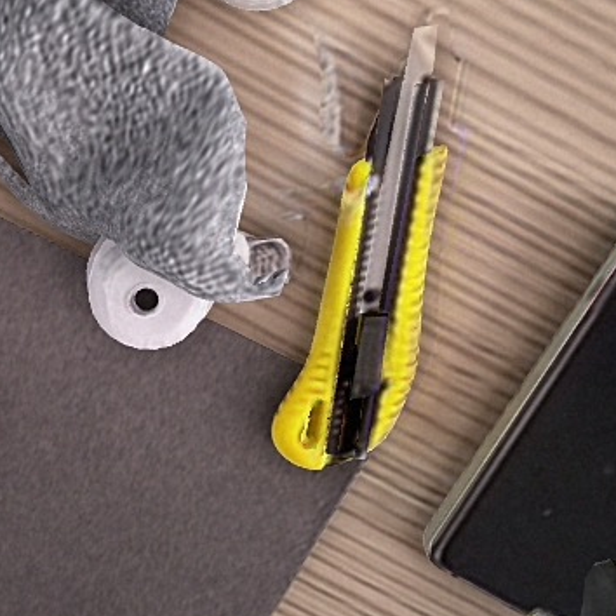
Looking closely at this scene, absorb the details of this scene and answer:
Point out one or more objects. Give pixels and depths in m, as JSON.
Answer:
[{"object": "black smartphone", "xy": [569, 489], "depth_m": 0.333}, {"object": "gray knitted cloth", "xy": [117, 169], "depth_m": 0.275}, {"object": "yellow utility knife", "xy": [347, 425], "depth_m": 0.323}]

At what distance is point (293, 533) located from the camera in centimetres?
35.0

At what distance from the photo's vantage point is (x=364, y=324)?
0.31m

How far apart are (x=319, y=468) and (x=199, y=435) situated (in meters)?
0.05

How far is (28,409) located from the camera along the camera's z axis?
1.097ft

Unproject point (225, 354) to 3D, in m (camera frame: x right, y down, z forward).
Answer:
(-0.033, 0.018, 0.330)

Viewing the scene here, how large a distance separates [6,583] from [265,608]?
10.9 cm

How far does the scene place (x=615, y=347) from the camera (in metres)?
0.32

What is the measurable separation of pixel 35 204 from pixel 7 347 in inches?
2.51

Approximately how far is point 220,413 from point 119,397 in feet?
0.13

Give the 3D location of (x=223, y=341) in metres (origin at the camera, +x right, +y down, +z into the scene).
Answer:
(-0.033, 0.013, 0.328)

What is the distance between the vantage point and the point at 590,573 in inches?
4.02

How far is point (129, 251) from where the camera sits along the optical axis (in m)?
0.27

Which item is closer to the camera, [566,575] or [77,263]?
[77,263]

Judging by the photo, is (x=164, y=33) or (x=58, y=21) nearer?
(x=58, y=21)

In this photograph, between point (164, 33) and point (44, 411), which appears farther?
point (44, 411)

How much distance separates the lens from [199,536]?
0.35m

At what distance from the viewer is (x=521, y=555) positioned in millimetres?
340
